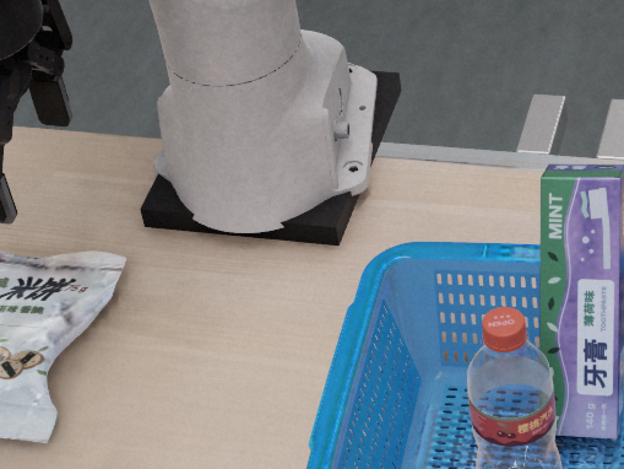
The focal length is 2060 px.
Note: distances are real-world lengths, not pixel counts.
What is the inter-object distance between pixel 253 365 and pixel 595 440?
0.904 feet

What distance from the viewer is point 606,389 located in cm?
144.3

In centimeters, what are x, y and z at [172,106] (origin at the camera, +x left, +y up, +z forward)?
(11.3, 10.3, 166.5)

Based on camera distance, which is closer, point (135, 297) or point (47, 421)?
point (47, 421)

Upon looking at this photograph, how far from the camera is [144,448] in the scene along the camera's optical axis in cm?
153.9

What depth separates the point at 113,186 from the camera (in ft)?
5.817

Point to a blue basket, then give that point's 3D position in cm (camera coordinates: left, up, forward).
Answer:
(403,301), at (-6.8, -4.9, 151.4)

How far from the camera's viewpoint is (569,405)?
145.3 centimetres

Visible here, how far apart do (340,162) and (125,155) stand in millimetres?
207

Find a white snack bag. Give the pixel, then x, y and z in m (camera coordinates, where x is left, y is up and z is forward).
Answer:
[34, 301], at (0.218, -0.053, 1.623)

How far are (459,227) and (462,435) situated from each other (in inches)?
9.07

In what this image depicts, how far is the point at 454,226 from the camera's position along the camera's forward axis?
167.5 cm

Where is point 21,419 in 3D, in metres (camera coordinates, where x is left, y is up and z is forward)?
(0.220, -0.140, 1.564)

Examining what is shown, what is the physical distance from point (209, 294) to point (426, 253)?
9.06 inches

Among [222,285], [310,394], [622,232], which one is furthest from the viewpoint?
[222,285]

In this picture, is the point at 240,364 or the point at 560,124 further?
the point at 560,124

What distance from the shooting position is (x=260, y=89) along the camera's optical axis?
5.264ft

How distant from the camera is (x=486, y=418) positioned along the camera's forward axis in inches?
54.11

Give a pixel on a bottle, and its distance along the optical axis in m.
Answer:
(502, 404), 1.360 m

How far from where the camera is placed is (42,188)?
178.4 centimetres
